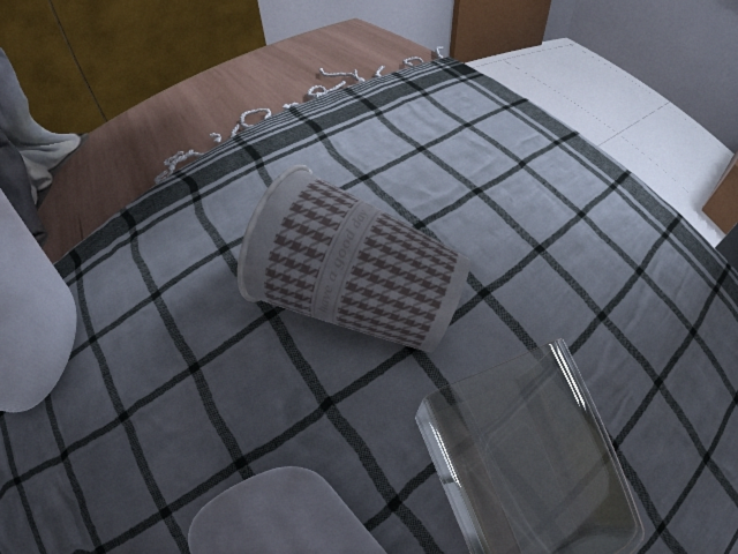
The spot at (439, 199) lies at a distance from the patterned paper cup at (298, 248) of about 13 centimeters.
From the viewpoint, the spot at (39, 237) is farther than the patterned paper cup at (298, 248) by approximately 10 centimeters.
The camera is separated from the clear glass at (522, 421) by 12 centimeters.
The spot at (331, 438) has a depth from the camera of 17 centimeters.
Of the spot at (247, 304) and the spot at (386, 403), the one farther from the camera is the spot at (247, 304).
